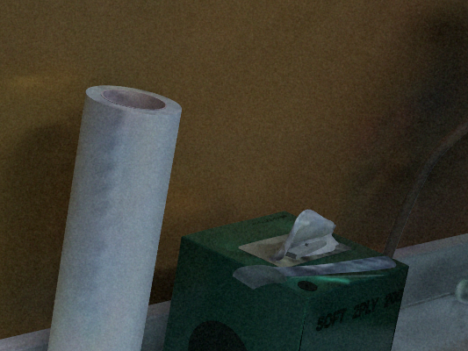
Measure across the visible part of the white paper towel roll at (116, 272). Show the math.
Real size ≈ 5.5 cm
Endpoints: (60, 264), (152, 277)
Apparent size = √((152 - 60)² + (277 - 264)²) = 93 px
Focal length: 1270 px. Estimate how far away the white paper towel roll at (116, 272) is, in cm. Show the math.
Distance from the camera = focal length × real size / apparent size = 1270 × 5.5 / 93 = 75.1 cm
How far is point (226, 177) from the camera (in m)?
0.915
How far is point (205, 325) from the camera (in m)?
0.819
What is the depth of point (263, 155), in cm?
93.8
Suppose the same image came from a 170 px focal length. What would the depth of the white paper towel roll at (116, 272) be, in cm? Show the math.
Distance from the camera = focal length × real size / apparent size = 170 × 5.5 / 93 = 10.1 cm
